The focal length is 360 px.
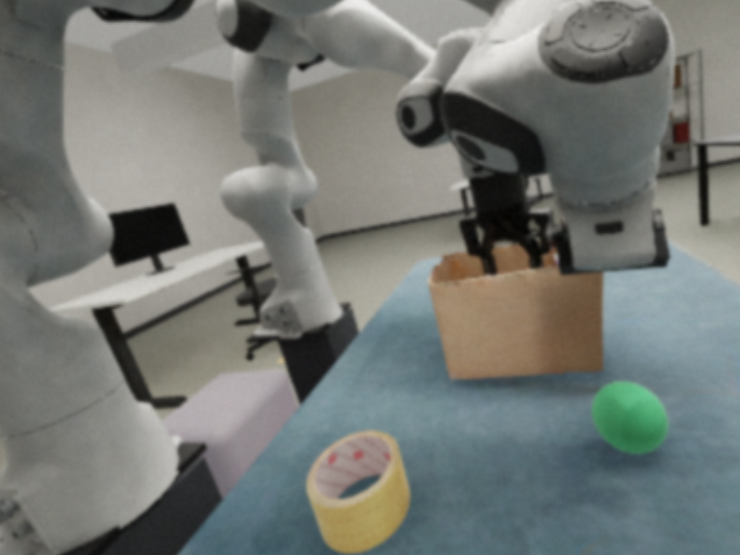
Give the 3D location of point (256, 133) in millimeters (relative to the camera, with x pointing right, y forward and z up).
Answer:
(-216, 779, 303)

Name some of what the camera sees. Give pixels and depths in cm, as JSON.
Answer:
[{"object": "yellow tape", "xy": [367, 514], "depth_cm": 33.4}, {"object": "green ball", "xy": [640, 415], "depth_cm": 30.5}]

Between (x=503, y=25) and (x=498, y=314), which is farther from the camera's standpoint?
(x=498, y=314)

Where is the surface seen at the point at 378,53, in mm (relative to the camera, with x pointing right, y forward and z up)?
(25, 586, 376)

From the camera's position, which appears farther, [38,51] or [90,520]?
[90,520]

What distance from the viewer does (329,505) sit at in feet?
1.10

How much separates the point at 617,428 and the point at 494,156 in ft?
0.91

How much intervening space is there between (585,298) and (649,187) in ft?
0.63

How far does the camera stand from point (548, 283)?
0.43 meters

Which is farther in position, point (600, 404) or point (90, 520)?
point (90, 520)

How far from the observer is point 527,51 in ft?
0.70

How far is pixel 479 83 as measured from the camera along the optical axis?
0.848ft

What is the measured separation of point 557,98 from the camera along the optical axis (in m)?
0.20

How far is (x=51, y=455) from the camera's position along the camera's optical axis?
45.0 centimetres

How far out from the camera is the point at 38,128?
1.295 feet

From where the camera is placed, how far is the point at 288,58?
2.346ft

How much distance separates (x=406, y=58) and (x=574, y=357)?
21.26 inches

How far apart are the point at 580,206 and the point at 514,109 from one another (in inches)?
4.31
